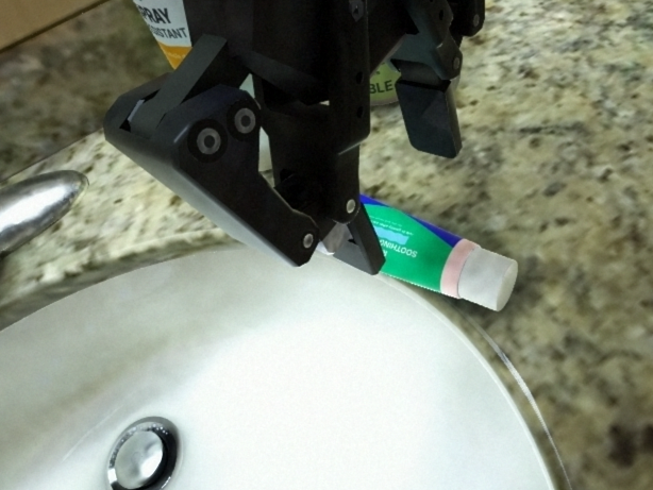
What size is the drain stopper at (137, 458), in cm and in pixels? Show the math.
Physical span ≈ 3.5 cm
Opposite edges: (123, 444), (157, 478)
Span in the image = √((157 - 123)² + (478 - 444)²) = 48 px
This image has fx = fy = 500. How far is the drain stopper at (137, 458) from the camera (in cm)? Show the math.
Distance from the camera = focal length × physical span / span in the image = 500 × 3.5 / 48 = 36.5 cm
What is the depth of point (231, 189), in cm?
10.9
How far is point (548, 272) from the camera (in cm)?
23.0
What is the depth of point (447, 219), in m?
0.259
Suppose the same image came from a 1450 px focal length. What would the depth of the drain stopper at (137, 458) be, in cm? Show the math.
Distance from the camera = focal length × physical span / span in the image = 1450 × 3.5 / 48 = 105.7 cm
